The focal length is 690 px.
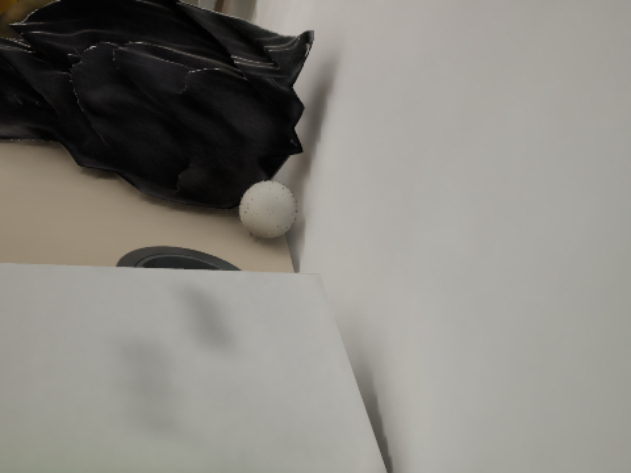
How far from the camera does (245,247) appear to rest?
437 millimetres

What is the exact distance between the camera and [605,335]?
0.15 meters

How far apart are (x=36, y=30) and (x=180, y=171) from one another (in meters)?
0.14

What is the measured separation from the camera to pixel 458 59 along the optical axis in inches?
10.50

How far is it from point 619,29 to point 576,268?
6.0 centimetres

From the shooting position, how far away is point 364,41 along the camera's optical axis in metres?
0.41

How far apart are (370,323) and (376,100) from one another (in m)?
0.13

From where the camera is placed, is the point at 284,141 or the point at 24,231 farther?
the point at 284,141

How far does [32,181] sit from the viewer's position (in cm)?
42.8

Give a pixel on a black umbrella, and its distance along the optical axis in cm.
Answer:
(195, 142), 47.0 cm

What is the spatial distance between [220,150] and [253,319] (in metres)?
0.24

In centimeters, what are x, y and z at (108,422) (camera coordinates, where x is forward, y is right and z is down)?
(20.0, -6.1, 5.5)

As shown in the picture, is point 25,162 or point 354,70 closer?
point 354,70

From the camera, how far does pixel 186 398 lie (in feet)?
0.71

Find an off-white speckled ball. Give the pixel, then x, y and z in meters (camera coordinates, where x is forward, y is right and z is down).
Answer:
[276, 217], at (0.441, -0.025, -0.012)

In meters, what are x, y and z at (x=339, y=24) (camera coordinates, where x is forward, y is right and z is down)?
(0.494, 0.017, -0.152)

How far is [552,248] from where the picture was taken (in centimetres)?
17.8

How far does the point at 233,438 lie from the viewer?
21.4 cm

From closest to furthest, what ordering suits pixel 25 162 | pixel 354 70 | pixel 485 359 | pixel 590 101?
pixel 590 101
pixel 485 359
pixel 354 70
pixel 25 162
